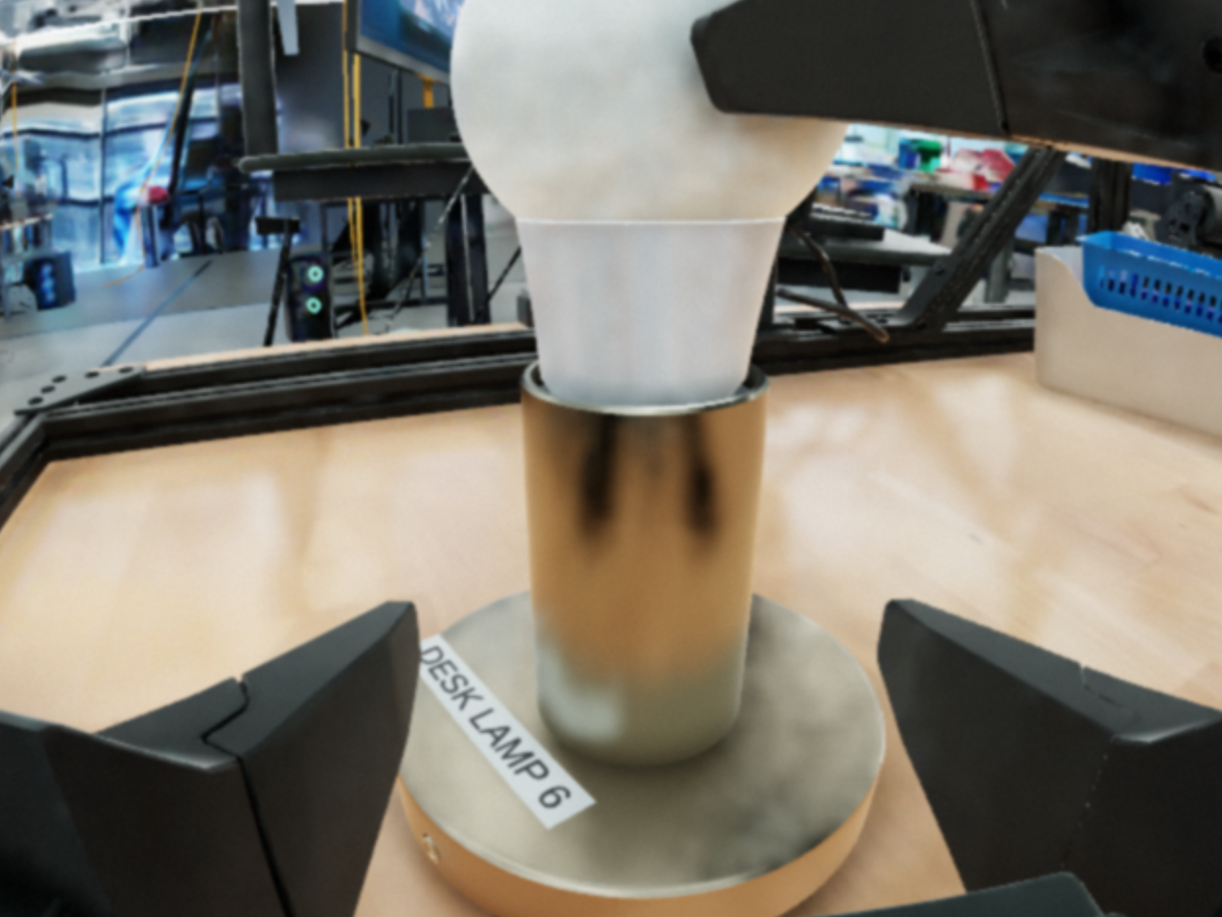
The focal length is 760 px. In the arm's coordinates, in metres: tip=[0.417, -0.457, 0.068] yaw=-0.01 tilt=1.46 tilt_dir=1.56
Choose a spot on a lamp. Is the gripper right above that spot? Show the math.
Lamp: at (649, 665)
Where the gripper would land: (644, 790)
Error right in the image: about 0.000 m
Error up in the image: about 0.006 m
Image right, in the arm's axes = (cos(yaw), sin(yaw)) = (cos(-0.01), sin(-0.01)) = (1.000, -0.010)
Image up, in the arm's axes = (-sin(yaw), cos(yaw)) = (0.010, 1.000)
Move = error right * image right + error up * image up = 0.000 * (1.000, -0.010) + 0.006 * (0.010, 1.000) = (0.000, 0.006) m
Goal = tip + move = (0.417, -0.457) + (0.000, 0.006) = (0.417, -0.451) m
Length of the move = sqrt(0.000^2 + 0.006^2) = 0.006 m
Lined up (within 0.02 m)? 0.006 < 0.02, so yes
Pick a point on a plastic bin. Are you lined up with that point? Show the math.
Plastic bin: at (1170, 361)
Where the gripper would land: (644, 790)
Error right in the image: about 0.307 m
Error up in the image: about 0.240 m
Image right, in the arm's axes = (cos(yaw), sin(yaw)) = (cos(-0.01), sin(-0.01)) = (1.000, -0.010)
Image up, in the arm's axes = (-sin(yaw), cos(yaw)) = (0.010, 1.000)
Move = error right * image right + error up * image up = 0.307 * (1.000, -0.010) + 0.240 * (0.010, 1.000) = (0.309, 0.237) m
Goal = tip + move = (0.417, -0.457) + (0.309, 0.237) = (0.726, -0.220) m
Length of the move = sqrt(0.309^2 + 0.237^2) = 0.389 m
Lined up (within 0.02 m)? 0.389 >= 0.02, so no
